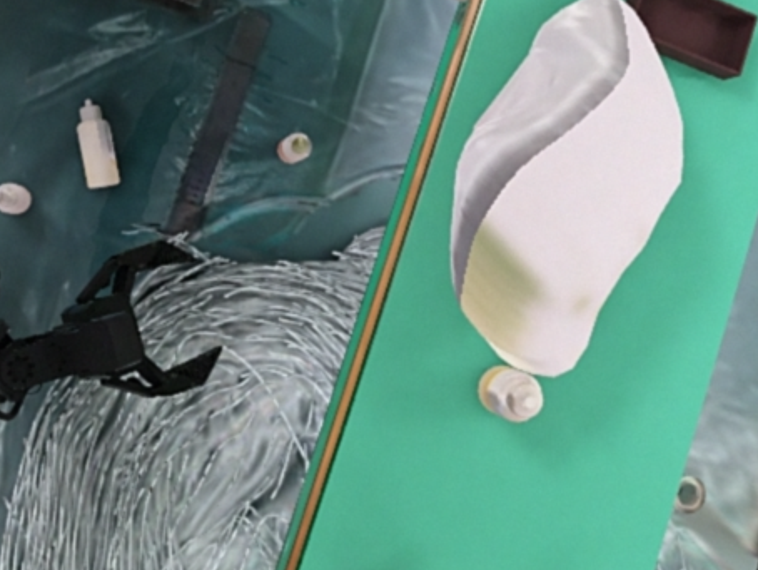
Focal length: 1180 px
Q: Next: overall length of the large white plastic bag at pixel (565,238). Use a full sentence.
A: The maximum extent of the large white plastic bag at pixel (565,238) is roughly 29.9 centimeters.
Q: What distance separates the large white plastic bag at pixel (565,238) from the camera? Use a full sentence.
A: The picture puts the large white plastic bag at pixel (565,238) at a depth of 94.0 centimeters.
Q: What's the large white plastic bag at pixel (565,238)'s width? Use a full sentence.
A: Edge to edge, the large white plastic bag at pixel (565,238) spans 16.8 centimeters.
